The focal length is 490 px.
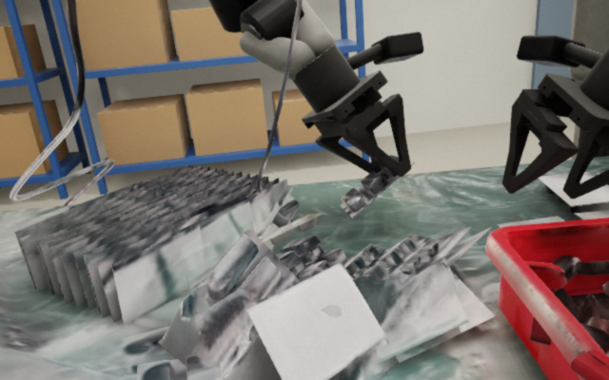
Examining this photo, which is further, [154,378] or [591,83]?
[591,83]

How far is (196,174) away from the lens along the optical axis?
0.61 m

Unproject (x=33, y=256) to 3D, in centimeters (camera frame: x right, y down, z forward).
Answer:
(-25.8, 6.3, 47.2)

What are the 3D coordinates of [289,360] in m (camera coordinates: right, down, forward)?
(-0.009, 0.108, 0.313)

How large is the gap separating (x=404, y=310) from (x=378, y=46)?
283 millimetres

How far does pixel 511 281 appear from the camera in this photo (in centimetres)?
33.9

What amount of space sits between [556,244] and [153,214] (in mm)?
370

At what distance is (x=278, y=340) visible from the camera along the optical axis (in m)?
0.32

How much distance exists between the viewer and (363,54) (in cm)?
51.4

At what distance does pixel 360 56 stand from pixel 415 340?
296mm

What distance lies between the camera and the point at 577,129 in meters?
0.91

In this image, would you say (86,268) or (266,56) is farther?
(266,56)

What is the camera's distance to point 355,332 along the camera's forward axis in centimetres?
34.5

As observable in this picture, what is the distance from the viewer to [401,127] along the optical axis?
0.49 metres

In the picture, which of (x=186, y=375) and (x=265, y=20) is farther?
(x=265, y=20)

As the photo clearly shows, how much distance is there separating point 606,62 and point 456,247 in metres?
0.19

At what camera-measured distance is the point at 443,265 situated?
39.6 centimetres
